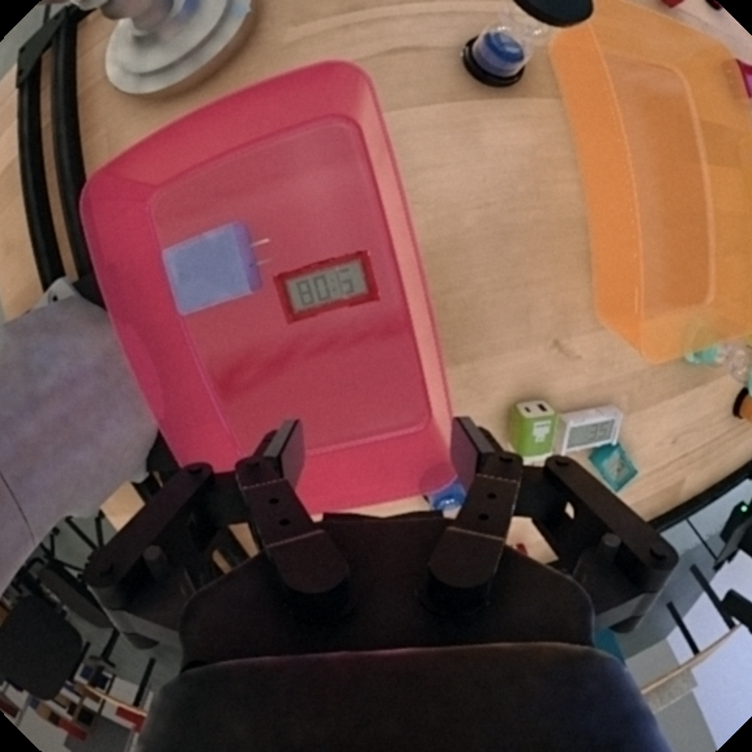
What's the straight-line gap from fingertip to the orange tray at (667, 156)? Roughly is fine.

Distance from the claw tips to the orange tray at (667, 156) is estimated at 13 inches.

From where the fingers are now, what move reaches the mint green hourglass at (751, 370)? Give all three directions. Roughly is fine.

The end effector reaches the mint green hourglass at (751, 370) with its fingertips after moving 12 inches to the right, 1 inch up and 1 inch forward.

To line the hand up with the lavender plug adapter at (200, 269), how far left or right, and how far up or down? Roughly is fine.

For the TCP to aim directly at the lavender plug adapter at (200, 269), the required in-plane correction is 4 inches to the left and 3 inches up.

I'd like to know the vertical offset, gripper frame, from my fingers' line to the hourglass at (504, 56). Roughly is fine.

Looking through the wrist camera, the vertical separation between the gripper's forward line and the hourglass at (504, 56) is 9 inches up.

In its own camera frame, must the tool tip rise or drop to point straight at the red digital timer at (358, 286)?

Per the wrist feed, pointing the jaws at the red digital timer at (358, 286) needs a move up.

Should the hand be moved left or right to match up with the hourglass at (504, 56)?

Measured against the claw, the hourglass at (504, 56) lies right.

